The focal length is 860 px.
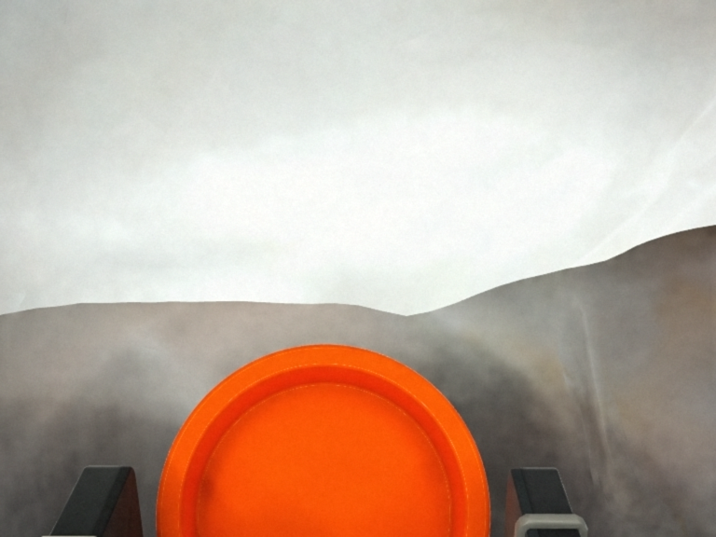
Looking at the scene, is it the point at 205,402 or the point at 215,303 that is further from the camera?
the point at 215,303

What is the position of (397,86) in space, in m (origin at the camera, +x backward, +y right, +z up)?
(-0.113, 0.005, 0.024)

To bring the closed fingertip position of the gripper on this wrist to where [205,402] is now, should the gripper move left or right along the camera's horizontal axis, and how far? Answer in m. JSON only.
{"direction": "left", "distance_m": 0.018}

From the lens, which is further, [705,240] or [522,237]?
[705,240]

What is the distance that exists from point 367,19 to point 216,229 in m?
0.034

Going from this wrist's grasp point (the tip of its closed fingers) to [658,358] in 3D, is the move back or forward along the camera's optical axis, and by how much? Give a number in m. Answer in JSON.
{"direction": "forward", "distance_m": 0.063}

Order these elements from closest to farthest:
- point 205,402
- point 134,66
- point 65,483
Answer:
point 134,66
point 205,402
point 65,483

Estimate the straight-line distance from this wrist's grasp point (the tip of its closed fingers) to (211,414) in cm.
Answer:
2.2

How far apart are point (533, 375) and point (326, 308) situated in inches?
1.95

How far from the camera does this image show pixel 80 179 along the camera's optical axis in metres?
0.112

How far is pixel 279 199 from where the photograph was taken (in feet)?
0.379

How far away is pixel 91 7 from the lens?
0.100 metres

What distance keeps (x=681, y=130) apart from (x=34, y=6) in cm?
8.5

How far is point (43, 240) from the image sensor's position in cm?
11.6

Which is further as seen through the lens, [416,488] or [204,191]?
[416,488]

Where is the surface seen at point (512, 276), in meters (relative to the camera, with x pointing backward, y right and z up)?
(-0.120, 0.021, -0.001)

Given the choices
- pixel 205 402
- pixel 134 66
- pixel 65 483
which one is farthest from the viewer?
pixel 65 483

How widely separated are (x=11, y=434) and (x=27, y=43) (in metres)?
0.116

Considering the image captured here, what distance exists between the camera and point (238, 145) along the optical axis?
11.3 cm

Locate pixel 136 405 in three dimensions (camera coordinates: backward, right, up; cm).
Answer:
(-19.2, -4.9, -3.0)

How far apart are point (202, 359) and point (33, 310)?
4.1 centimetres

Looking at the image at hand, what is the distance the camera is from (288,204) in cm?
11.6

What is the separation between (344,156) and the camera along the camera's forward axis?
4.56 inches

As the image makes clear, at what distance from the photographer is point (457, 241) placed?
11.9 cm

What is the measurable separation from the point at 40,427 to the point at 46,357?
0.016 metres

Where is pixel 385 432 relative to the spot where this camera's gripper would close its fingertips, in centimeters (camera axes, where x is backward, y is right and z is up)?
(-0.8, 1.0, 1.0)

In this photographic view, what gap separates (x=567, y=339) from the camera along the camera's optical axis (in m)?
0.196
